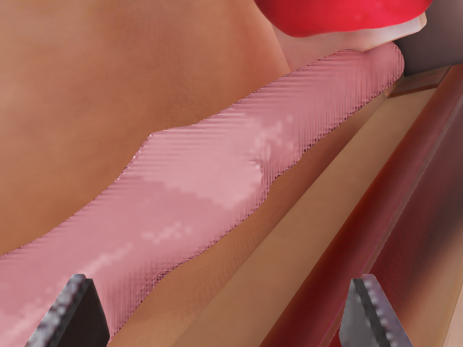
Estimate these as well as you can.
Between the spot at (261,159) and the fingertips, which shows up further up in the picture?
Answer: the spot at (261,159)
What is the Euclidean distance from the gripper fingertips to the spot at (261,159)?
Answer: 7.8 inches
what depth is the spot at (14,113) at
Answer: 12.2 inches
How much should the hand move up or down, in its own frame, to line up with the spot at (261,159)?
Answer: down 1.5 inches
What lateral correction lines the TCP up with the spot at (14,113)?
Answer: left 8.2 inches
